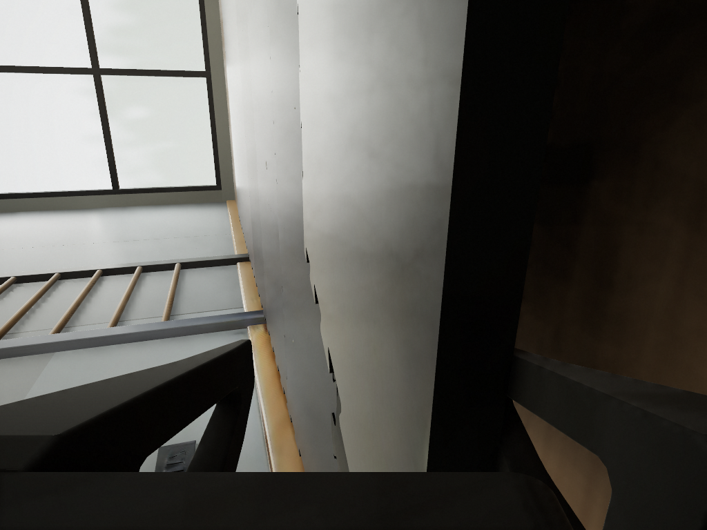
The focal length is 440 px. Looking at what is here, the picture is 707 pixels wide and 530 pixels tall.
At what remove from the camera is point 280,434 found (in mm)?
1095

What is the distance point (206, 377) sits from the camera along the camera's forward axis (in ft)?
0.286

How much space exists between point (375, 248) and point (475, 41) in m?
0.080

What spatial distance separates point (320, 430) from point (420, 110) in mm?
667

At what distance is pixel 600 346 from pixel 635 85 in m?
0.092

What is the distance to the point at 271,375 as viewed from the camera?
1.345 metres

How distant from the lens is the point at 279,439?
1.076 m

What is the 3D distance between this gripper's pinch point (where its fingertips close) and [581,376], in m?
0.061

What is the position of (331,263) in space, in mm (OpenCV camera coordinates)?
(-14, -1, 275)

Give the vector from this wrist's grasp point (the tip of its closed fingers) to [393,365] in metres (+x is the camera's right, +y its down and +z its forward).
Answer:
(0.009, 0.002, 0.003)

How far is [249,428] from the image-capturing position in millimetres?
1133

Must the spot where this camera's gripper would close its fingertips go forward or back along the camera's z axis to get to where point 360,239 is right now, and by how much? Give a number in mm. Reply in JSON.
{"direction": "forward", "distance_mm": 47}

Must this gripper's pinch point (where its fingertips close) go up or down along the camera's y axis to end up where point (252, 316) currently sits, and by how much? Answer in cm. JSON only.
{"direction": "down", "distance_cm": 16.9}

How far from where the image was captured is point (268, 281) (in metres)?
1.325

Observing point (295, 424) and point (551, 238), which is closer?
point (551, 238)

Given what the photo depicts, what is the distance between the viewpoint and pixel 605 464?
0.064 m

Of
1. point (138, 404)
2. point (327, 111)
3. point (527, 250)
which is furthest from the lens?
point (327, 111)

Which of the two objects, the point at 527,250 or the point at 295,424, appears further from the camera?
the point at 295,424

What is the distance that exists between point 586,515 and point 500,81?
188mm

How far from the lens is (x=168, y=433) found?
7.1cm

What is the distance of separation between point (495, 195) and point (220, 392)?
6.9cm

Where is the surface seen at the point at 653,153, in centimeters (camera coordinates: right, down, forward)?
(9.5, -3.5, 14.1)

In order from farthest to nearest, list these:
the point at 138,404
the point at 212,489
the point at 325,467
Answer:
the point at 325,467 → the point at 138,404 → the point at 212,489

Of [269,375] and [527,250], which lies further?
[269,375]

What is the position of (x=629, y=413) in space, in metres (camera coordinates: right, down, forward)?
(0.036, 0.019, 0.058)

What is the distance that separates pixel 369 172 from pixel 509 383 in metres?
0.082

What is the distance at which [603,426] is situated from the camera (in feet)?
0.209
